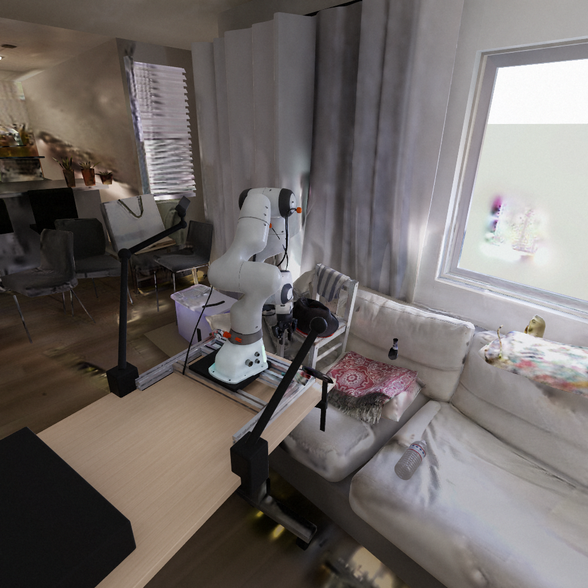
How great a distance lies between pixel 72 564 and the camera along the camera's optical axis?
702mm

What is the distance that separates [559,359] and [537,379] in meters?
0.12

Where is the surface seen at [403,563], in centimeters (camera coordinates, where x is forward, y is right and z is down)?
(141.1, 41.4, 101.7)

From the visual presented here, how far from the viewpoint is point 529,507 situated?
1276 mm

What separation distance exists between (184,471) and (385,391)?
2.938 feet

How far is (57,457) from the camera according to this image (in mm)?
927

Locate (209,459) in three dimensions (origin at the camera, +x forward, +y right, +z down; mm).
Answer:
(1040, -234, 462)

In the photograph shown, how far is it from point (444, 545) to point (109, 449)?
1071 mm

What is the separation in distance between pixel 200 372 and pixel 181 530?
21.33 inches

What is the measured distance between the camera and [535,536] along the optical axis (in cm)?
118.3

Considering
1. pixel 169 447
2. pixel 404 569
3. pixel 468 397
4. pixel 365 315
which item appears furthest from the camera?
pixel 365 315

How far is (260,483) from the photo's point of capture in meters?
1.02

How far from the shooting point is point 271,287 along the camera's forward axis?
121.0 cm

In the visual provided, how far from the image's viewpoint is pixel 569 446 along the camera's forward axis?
139.6 cm

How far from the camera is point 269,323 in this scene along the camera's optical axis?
213.6 cm

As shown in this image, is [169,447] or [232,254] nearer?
[169,447]
